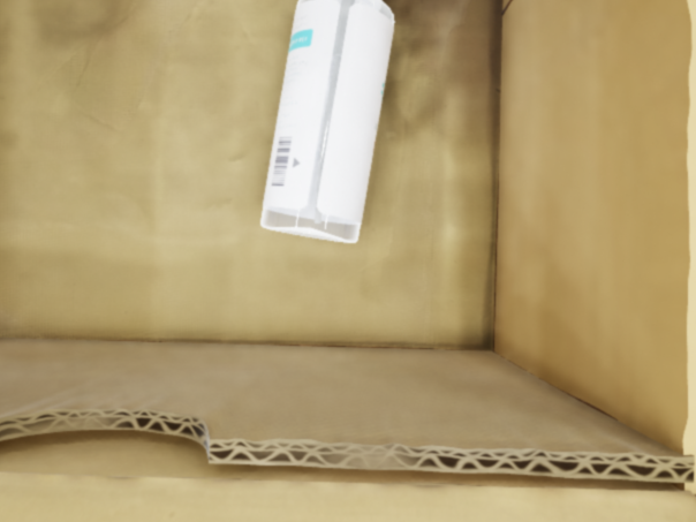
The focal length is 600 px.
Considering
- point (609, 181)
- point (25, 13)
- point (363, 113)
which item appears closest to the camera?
point (609, 181)

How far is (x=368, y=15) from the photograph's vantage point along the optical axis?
0.725ft

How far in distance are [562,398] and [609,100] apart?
0.258 ft

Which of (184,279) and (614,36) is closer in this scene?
(614,36)

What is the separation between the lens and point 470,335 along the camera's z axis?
0.846ft

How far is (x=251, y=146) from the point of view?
0.258m

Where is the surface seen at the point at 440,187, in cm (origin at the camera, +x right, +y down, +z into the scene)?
(4.0, -3.2, 25.8)

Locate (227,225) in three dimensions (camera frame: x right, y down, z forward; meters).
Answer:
(-0.052, -0.015, 0.257)

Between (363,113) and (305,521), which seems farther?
(363,113)

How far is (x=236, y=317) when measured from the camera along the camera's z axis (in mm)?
257

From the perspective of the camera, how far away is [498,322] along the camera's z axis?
0.252 metres

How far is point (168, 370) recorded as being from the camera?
7.45 inches

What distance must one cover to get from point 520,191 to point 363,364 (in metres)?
0.087

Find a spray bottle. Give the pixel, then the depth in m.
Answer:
(327,116), 0.219 m

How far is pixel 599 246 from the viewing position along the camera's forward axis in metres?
0.152

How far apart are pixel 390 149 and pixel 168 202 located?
0.098 metres

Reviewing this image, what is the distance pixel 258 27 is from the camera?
25.8 centimetres

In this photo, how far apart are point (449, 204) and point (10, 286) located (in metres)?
0.192
